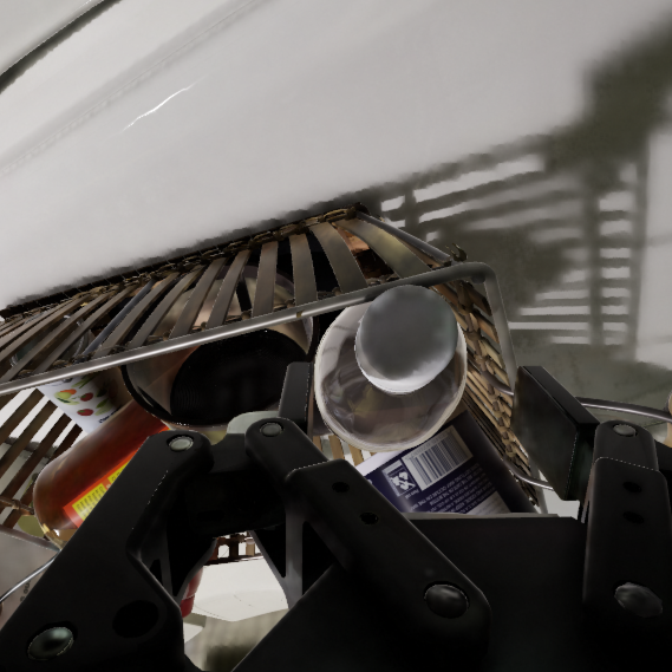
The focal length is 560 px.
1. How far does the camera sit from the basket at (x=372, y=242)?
21.5 centimeters
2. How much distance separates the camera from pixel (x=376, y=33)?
20.6 centimeters
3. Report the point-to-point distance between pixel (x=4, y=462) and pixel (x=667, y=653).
37.1 centimeters
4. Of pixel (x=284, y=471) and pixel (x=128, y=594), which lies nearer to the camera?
pixel (x=128, y=594)
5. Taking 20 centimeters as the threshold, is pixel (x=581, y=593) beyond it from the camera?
no
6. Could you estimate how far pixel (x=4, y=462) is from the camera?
34.4 centimeters
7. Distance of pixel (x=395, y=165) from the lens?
25.6 centimeters
